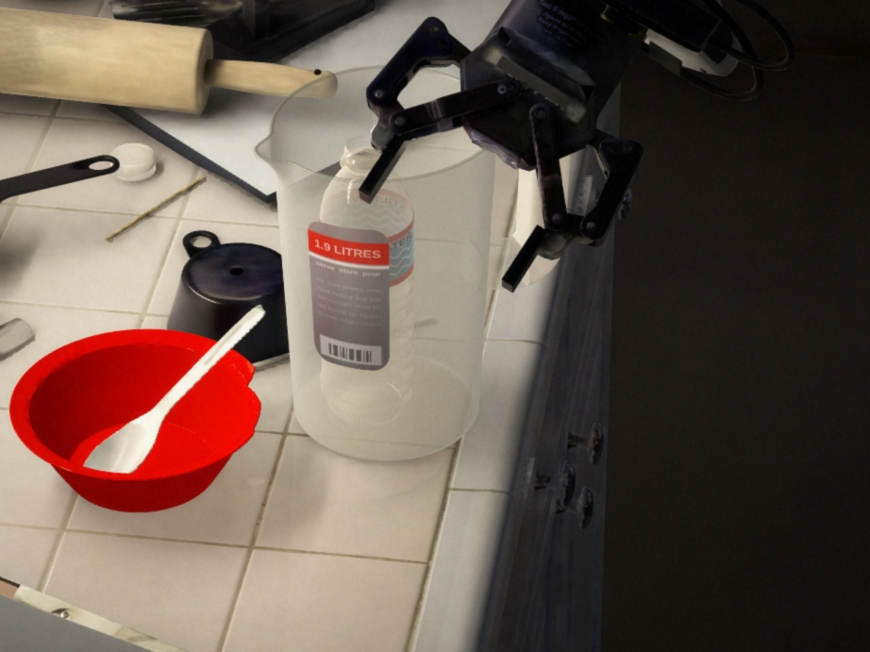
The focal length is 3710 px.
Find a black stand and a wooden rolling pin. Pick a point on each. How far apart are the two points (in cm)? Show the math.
Black stand: pixel (283, 18), depth ≈ 259.8 cm
Wooden rolling pin: pixel (72, 45), depth ≈ 249.3 cm
Offset across the image ≈ 13.9 cm
Depth offset = 259.8 − 249.3 = 10.5 cm
Total distance = √(offset across the image² + depth offset²) = √(13.9² + 10.5²) = 17.4 cm
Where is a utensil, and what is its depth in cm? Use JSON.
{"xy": [225, 3], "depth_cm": 266.0}
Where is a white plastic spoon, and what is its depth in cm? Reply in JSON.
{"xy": [109, 455], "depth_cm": 220.4}
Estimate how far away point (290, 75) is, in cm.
249.8
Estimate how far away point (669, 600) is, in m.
3.561
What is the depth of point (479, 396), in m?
2.275
